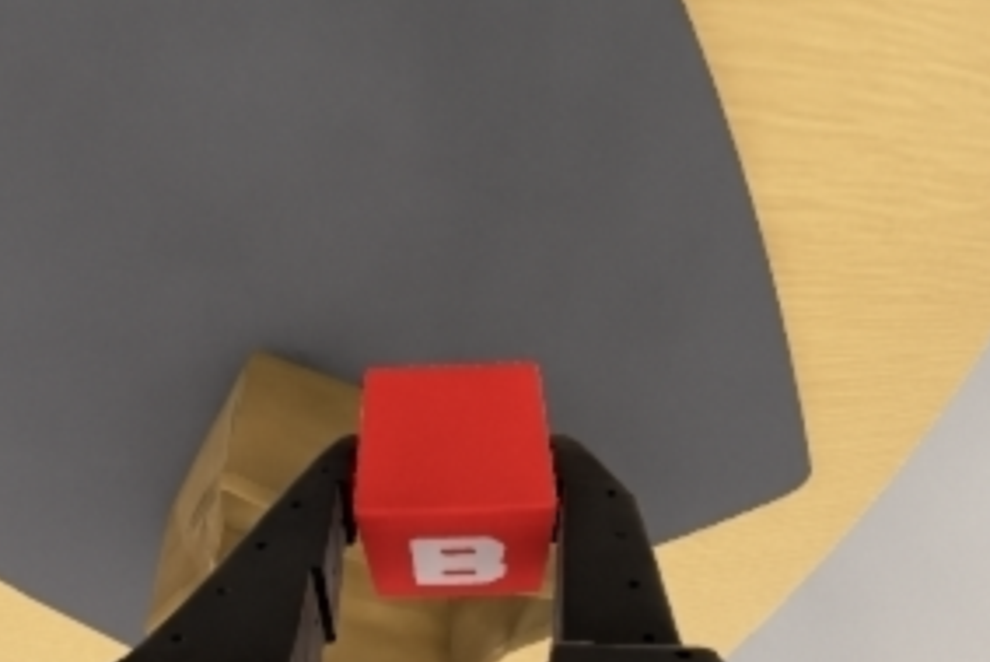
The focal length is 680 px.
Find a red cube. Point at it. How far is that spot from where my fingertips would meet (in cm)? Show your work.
Where the fingertips would meet: at (446, 444), depth ≈ 12.3 cm
Red cube: at (484, 432), depth ≈ 10.4 cm
Forward = object depth - fingertip depth = 10.4 - 12.3 = -1.9 cm
Right of the fingertips ≈ 0.5 cm
Down from the fingertips ≈ -0.5 cm
Straight-line distance = √(forward² + right² + down²) = √((-1.9)² + 0.5² + (-0.5)²) = 2.0 cm
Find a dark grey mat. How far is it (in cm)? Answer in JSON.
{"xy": [75, 85], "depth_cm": 13.3}
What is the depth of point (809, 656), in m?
0.617
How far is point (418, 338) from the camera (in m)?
0.188
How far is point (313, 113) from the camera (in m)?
0.142
